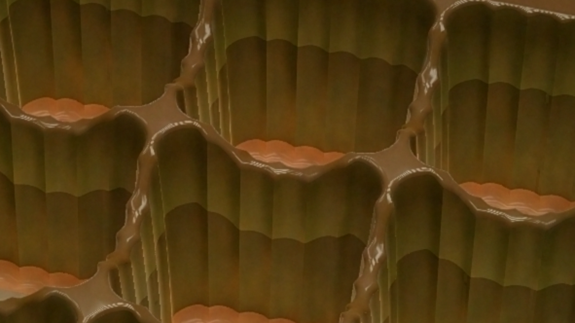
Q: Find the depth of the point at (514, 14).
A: About 60.1 cm
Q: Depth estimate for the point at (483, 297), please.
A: About 59.2 cm
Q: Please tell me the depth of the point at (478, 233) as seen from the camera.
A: About 57.9 cm
